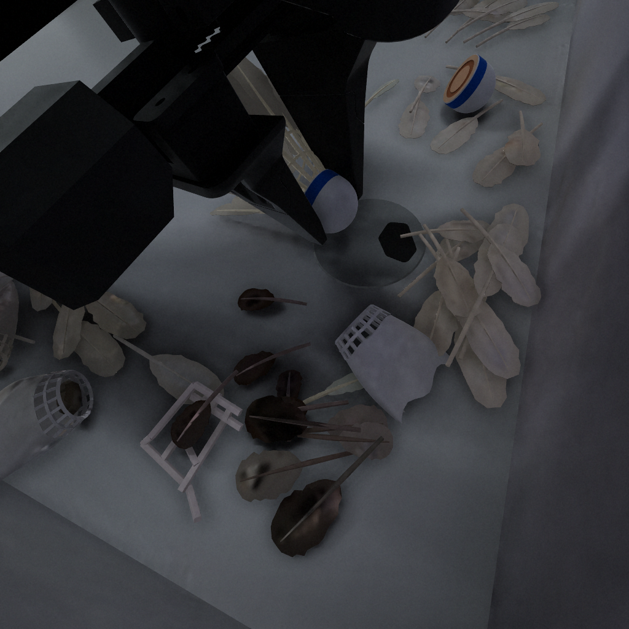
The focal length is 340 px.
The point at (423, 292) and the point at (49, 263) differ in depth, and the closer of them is the point at (49, 263).
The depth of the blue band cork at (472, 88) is 19 cm.
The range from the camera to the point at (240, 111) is 9 cm.
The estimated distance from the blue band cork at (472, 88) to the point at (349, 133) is 10 cm.
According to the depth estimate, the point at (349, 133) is 14 cm from the camera.
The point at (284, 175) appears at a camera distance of 12 cm.
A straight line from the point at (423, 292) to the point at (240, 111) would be 11 cm long.
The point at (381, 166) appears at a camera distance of 20 cm.
